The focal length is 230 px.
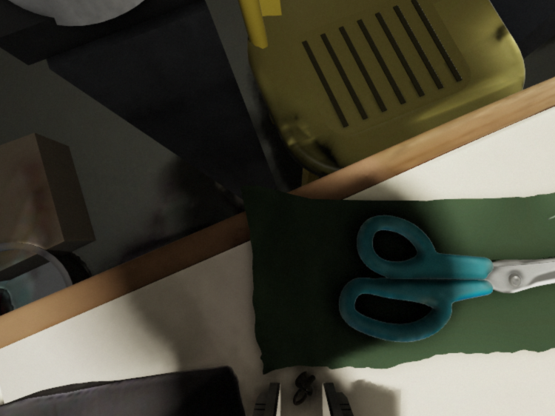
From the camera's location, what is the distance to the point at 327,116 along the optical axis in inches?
19.56

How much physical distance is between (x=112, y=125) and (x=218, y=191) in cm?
53.4

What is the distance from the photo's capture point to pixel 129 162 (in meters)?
1.009

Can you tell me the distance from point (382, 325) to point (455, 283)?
0.056 m

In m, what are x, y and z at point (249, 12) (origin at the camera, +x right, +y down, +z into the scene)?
(-0.048, -0.367, 0.445)

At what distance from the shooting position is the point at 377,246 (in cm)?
16.3

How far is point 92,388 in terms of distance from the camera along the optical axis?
6.48 inches

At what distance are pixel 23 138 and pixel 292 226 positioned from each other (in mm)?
1206

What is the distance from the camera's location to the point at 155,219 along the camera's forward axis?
3.186ft

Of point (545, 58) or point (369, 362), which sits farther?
point (545, 58)

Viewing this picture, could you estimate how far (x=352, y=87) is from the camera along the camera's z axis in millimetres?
496

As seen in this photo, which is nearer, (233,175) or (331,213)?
(331,213)

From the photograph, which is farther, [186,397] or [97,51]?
[97,51]

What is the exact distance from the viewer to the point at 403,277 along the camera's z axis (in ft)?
0.488

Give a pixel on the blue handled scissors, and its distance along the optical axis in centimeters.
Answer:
(434, 290), 14.6 centimeters

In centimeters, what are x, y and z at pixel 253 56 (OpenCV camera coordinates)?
(-4.5, -32.2, 50.2)

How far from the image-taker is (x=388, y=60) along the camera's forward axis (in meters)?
0.500

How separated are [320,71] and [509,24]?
17.69 inches
